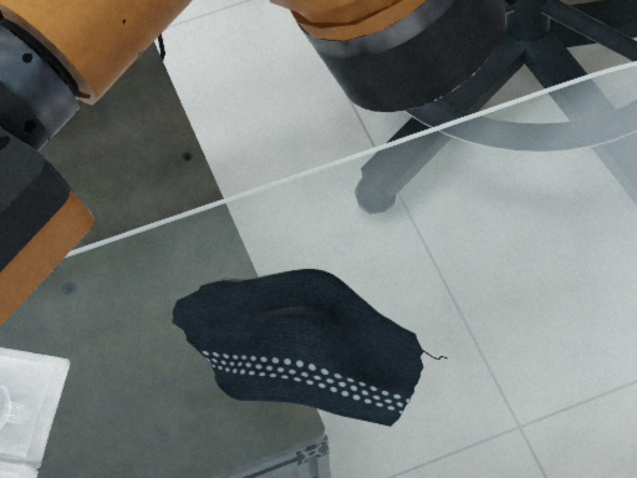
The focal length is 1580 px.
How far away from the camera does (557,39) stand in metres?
1.876

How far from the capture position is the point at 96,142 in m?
1.418

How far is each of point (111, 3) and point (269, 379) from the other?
213 mm

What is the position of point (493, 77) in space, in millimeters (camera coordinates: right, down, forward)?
(205, -189, 1854)

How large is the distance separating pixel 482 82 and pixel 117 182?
1.980ft

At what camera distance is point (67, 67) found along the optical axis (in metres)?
0.563

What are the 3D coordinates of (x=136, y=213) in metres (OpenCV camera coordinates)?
(-0.159, -0.022, 1.376)

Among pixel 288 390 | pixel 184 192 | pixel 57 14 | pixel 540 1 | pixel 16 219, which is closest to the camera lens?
pixel 16 219

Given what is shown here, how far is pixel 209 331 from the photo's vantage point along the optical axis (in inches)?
28.35

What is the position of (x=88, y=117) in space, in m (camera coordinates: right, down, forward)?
(-0.209, -0.110, 1.434)

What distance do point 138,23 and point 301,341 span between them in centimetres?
19.2

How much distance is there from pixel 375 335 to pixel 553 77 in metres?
1.189

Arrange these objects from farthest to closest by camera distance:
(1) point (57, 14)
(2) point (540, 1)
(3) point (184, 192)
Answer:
(2) point (540, 1) → (3) point (184, 192) → (1) point (57, 14)

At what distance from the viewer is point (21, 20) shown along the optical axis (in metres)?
0.554

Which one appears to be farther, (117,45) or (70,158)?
(70,158)

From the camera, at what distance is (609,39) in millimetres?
1789

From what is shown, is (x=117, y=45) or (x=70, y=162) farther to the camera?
(x=70, y=162)

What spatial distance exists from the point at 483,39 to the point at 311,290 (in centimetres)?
14.9

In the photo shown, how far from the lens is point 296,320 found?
695mm

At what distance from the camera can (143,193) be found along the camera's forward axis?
138.7 cm

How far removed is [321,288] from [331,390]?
0.051 metres

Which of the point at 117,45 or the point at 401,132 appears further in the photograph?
the point at 401,132

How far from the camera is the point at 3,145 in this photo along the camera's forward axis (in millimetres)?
517
